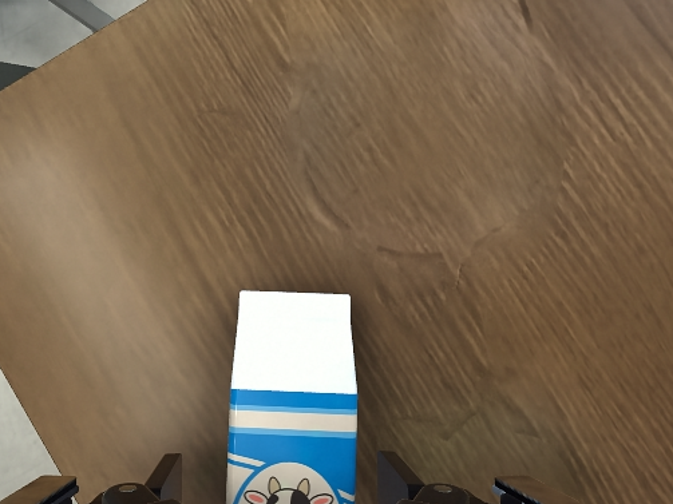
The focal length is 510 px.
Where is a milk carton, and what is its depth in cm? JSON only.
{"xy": [284, 425], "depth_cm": 15.4}
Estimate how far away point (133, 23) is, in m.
0.205
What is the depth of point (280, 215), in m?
0.199
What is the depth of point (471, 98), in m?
0.199
